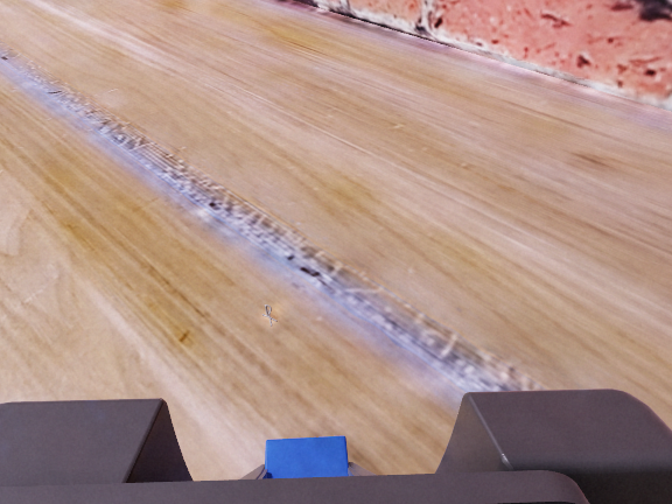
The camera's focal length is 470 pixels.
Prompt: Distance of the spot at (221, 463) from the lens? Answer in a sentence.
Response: The image puts the spot at (221, 463) at a depth of 173mm.

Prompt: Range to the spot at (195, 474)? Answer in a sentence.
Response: From where the picture was taken, the spot at (195, 474) is about 170mm away.

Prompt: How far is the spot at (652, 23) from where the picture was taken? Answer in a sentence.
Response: Relative to the camera, the spot at (652, 23) sits at a depth of 312mm.

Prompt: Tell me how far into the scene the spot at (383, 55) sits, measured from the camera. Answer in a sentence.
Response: Judging by eye, the spot at (383, 55) is 417mm from the camera.

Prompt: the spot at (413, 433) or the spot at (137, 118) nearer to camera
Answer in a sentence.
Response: Between the spot at (413, 433) and the spot at (137, 118), the one closer to the camera is the spot at (413, 433).

